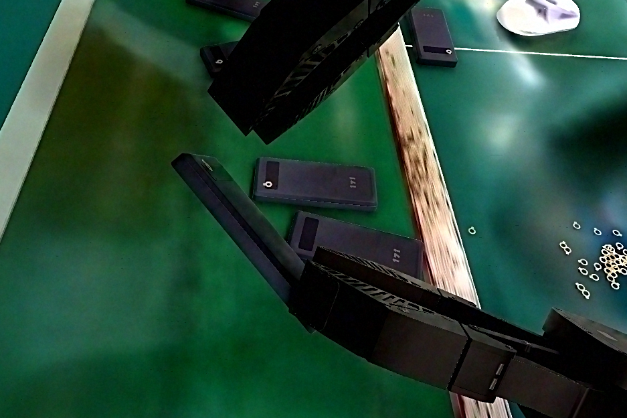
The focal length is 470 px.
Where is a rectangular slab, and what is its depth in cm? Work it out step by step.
Location: (298, 181)
Endpoints: (254, 178), (376, 190)
Size in pixels = √((376 - 254)² + (190 - 178)²) = 123 px
Real size ≈ 11.2 cm
Distance = focal length · real size / size in pixels = 470 · 11.2 / 123 = 42.8 cm
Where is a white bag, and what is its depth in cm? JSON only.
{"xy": [538, 5], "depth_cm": 60.1}
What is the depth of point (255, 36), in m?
0.193
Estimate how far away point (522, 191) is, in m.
0.457
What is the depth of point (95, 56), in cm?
53.7
